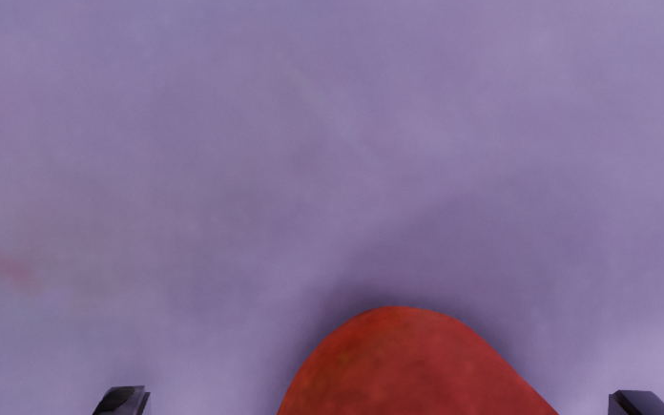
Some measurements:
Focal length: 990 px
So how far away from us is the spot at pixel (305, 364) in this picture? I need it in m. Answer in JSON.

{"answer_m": 0.164}

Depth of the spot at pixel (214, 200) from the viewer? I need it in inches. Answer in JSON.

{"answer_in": 7.0}

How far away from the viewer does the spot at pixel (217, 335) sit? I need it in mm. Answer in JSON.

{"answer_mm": 182}

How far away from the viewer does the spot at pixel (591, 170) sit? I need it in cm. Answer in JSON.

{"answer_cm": 17.9}

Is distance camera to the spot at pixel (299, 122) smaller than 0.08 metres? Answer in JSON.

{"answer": false}

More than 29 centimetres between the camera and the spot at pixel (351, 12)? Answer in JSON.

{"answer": false}

